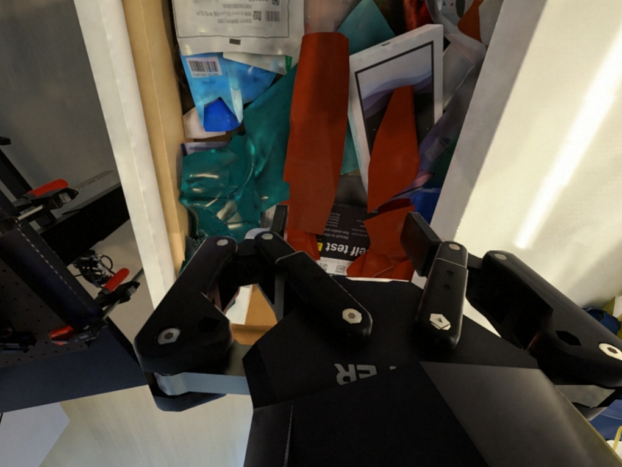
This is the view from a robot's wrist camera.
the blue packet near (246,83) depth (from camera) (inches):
11.4
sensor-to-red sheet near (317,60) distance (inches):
9.3
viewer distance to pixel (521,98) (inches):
6.5
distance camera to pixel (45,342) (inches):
19.0
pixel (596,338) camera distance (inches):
3.2
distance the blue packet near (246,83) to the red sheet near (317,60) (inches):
3.7
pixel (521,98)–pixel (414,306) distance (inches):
6.4
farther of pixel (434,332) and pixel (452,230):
pixel (452,230)
